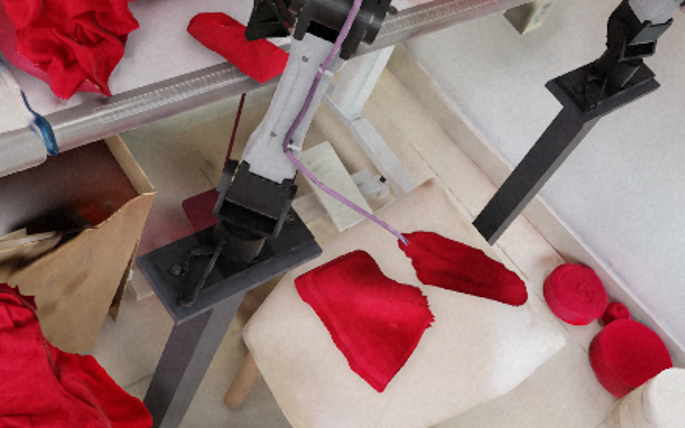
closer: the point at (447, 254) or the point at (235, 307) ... point at (235, 307)
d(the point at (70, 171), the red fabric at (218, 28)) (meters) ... 0.43
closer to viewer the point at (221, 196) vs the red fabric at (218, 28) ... point at (221, 196)
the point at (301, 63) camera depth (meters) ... 0.95
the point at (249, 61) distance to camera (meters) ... 1.34
